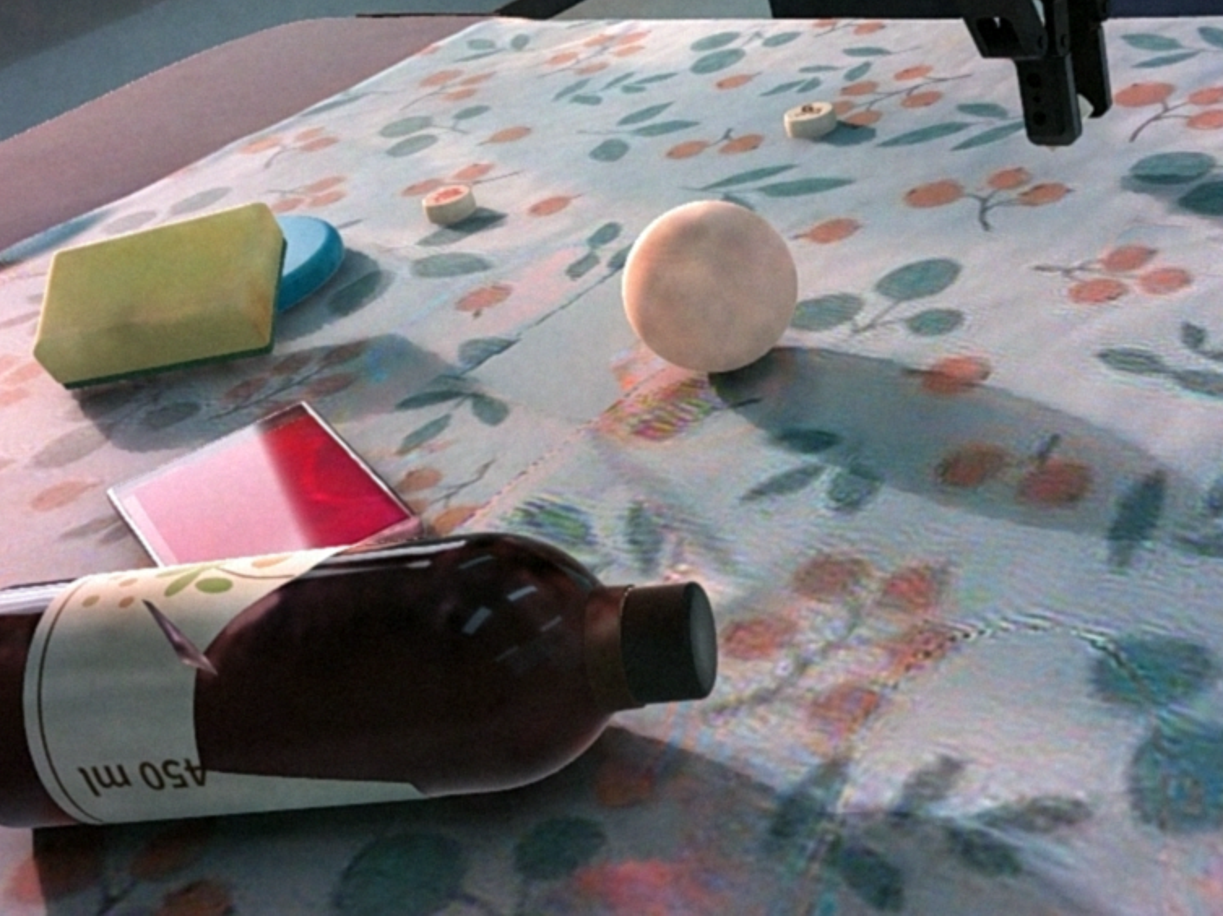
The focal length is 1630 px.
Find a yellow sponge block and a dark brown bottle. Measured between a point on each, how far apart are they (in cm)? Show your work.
Yellow sponge block: pixel (229, 312), depth ≈ 67.5 cm
Dark brown bottle: pixel (239, 682), depth ≈ 38.8 cm
Offset in the image plane ≈ 14.0 cm
Depth offset = 67.5 - 38.8 = 28.7 cm
Straight-line distance = sqrt(offset in the image plane^2 + depth offset^2) = sqrt(14.0^2 + 28.7^2) = 31.9 cm
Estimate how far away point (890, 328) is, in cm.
59.3
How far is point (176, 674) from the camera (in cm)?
39.2
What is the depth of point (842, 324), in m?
0.605
